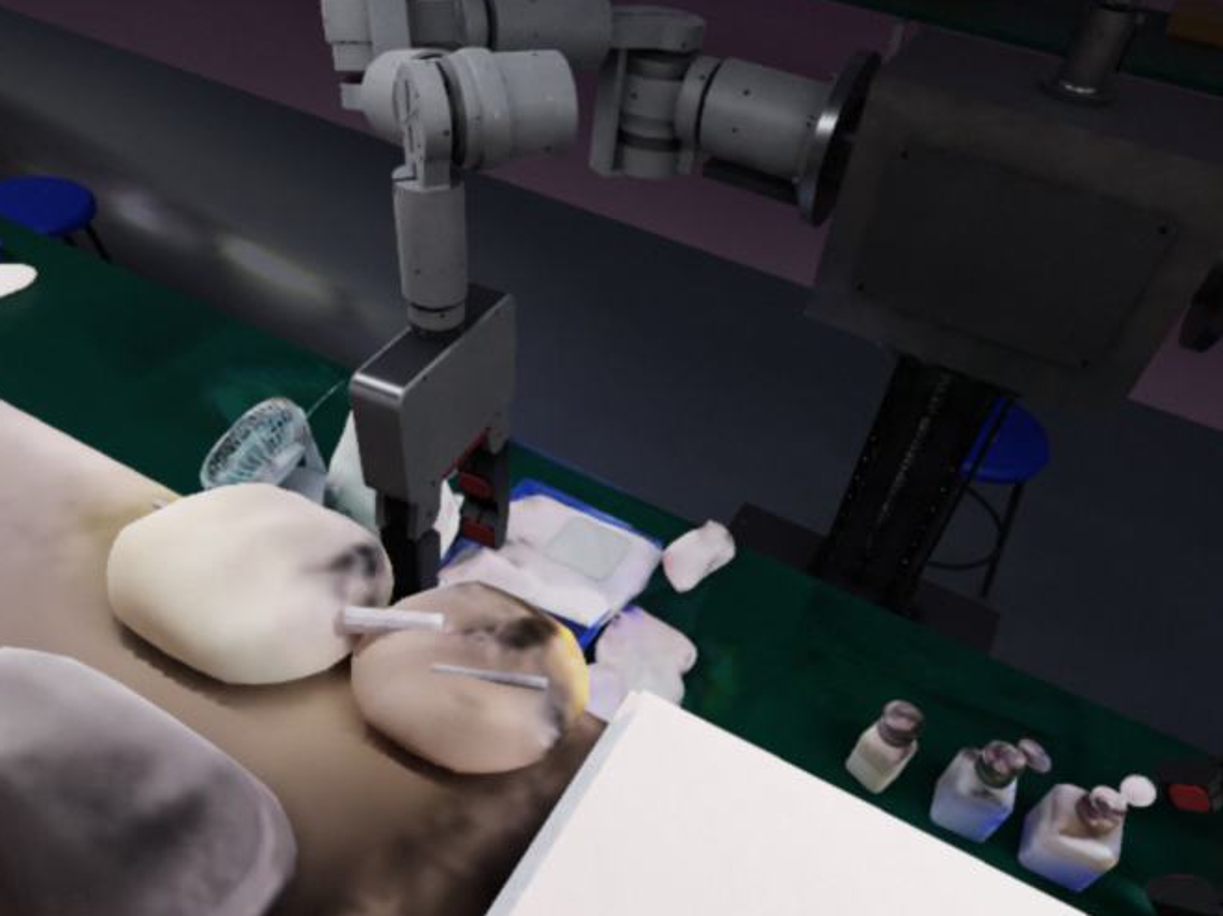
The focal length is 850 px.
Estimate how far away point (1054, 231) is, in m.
0.741
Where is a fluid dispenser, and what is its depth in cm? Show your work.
Pixel: (1060, 844)
Endpoints: (1028, 815), (1117, 860)
Span in pixels = √((1117 - 1028)² + (860 - 815)²) = 100 px
Real span ≈ 9.7 cm
Distance from the camera = focal length × real span / span in pixels = 850 × 9.7 / 100 = 82.5 cm
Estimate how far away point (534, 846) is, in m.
0.343
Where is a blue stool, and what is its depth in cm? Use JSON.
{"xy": [1012, 463], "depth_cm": 176.9}
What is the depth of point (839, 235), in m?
0.839
